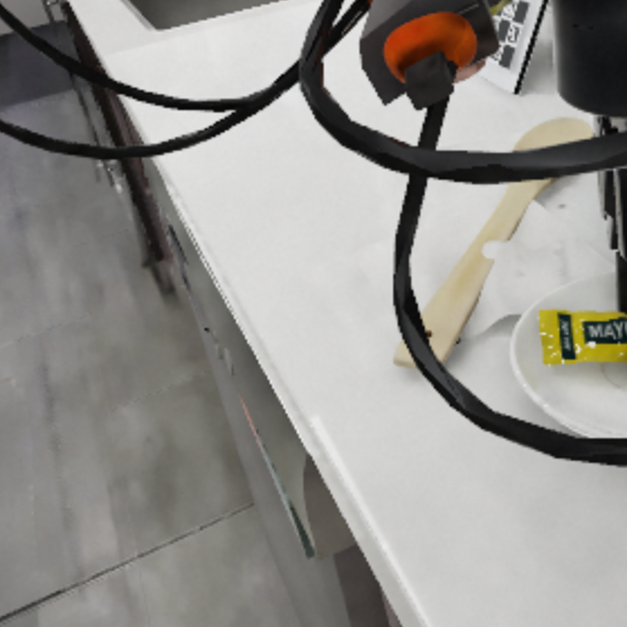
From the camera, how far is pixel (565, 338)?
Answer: Its depth is about 35 cm.
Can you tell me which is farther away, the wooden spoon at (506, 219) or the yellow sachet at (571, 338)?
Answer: The wooden spoon is further.
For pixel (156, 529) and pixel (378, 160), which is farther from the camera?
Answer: I think pixel (156, 529).
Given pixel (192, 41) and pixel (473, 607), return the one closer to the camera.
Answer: Pixel (473, 607) is in front.
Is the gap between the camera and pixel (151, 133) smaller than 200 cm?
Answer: yes
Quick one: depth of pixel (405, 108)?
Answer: 68 cm, roughly.
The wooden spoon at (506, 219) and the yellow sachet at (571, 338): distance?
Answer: Straight line: 14 cm.
